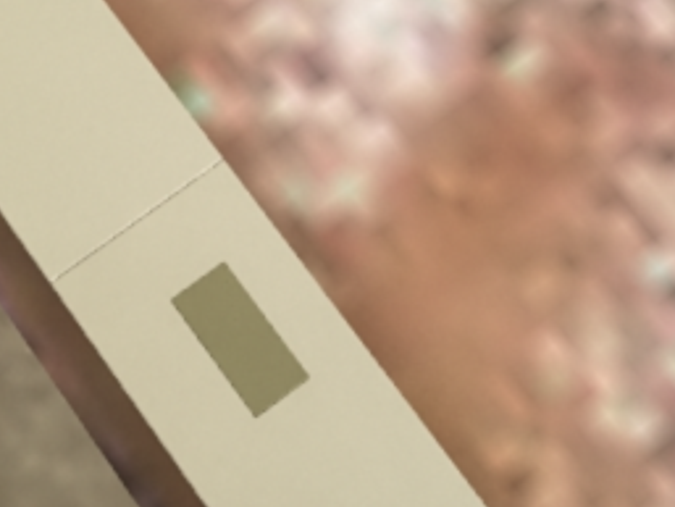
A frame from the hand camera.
The depth of the surface at (119, 353) is 5.1 inches.
The camera is separated from the off-white trim strip located at (245, 371) by 5.1 inches.
In the real scene, the surface at (179, 403) and the surface at (143, 287) are separated by 0.3 inches, point to point.
The camera's distance to the surface at (166, 392) comes out to 5.1 inches.
The camera sees the surface at (143, 287) at a depth of 5.2 inches.
The surface at (135, 190) has a depth from the camera of 5.2 inches.
The camera sees the surface at (179, 403) at a depth of 5.1 inches.
